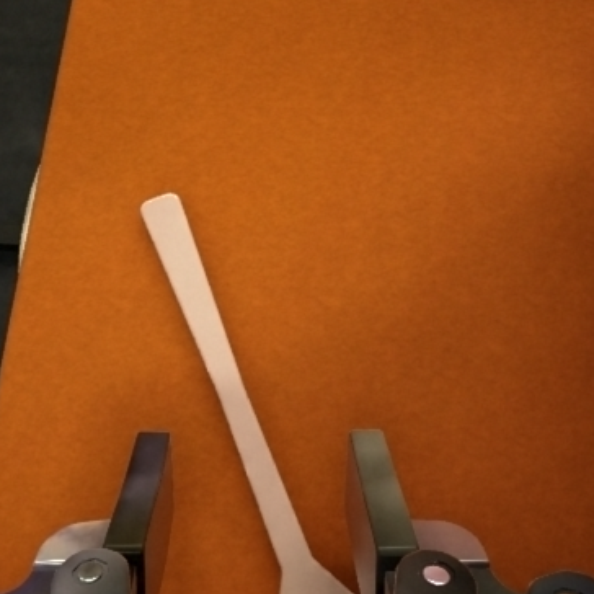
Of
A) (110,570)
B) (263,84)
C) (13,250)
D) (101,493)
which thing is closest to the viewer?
(110,570)

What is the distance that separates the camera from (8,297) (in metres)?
0.740

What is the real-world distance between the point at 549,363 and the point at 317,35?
0.394ft

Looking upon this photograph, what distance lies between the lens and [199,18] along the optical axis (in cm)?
20.6

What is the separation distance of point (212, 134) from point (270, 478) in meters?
0.100

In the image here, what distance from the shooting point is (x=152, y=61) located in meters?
0.201

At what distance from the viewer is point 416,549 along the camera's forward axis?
114 mm

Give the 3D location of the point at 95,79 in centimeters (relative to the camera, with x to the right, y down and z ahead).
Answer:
(-6.2, -6.7, 19.8)

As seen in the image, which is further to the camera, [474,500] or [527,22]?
[527,22]

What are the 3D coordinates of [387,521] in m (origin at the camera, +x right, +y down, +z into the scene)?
(0.016, 0.039, 0.119)

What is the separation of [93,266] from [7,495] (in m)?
0.063

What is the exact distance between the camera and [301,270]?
7.27 inches

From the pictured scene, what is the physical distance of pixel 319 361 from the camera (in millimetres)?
178

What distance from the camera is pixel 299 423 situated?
17.3 centimetres

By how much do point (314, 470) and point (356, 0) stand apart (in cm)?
14.7

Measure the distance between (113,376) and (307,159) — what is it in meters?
0.083

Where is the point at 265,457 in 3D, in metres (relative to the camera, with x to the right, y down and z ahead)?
(-0.008, 0.040, 0.167)

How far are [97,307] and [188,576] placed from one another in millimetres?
73

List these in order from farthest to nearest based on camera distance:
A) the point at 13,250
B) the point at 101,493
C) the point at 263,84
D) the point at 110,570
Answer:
1. the point at 13,250
2. the point at 263,84
3. the point at 101,493
4. the point at 110,570

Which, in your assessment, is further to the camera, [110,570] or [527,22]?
[527,22]

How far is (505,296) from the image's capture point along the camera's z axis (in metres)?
0.186

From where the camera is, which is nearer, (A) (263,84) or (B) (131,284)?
(B) (131,284)

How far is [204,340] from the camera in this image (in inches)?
6.85
